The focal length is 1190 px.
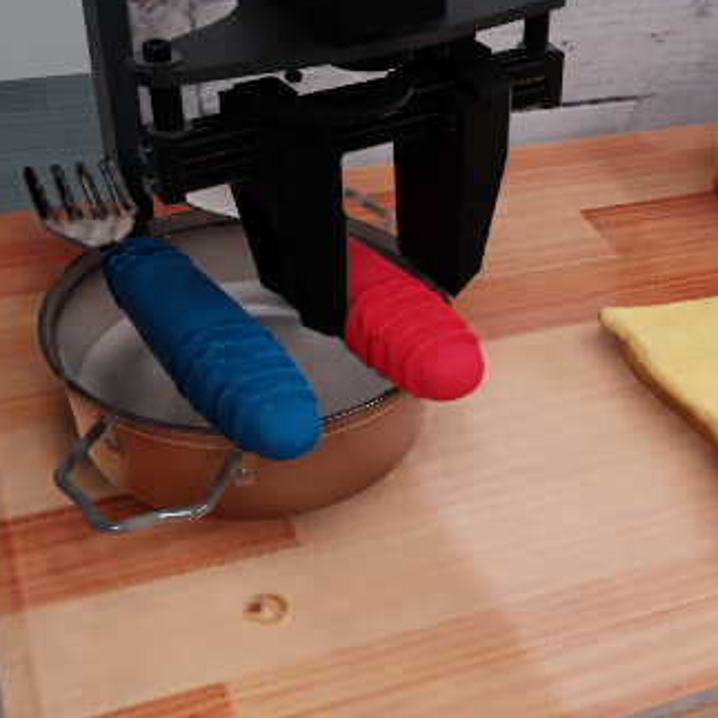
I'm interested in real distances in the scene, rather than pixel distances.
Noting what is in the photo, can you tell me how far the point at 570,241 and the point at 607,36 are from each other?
0.310 ft

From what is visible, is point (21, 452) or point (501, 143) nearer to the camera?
point (501, 143)

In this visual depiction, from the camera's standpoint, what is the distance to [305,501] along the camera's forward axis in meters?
0.284

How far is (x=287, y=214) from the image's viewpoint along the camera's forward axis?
0.247m

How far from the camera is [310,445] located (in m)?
0.244

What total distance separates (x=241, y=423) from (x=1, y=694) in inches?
2.89

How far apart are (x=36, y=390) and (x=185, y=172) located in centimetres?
11.4

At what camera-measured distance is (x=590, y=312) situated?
0.362m

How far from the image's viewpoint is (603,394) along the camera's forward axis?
32.9cm

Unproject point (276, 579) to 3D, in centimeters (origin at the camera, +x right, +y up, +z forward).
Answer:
(-1.8, -5.0, 27.4)

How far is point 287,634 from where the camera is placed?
0.261 m

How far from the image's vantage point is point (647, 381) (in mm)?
326

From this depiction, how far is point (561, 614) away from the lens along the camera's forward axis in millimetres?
263

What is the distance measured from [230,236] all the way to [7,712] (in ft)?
0.487

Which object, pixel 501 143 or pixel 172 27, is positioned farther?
pixel 172 27

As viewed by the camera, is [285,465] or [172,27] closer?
[285,465]

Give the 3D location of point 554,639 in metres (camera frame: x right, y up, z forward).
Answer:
(0.043, -0.062, 0.258)
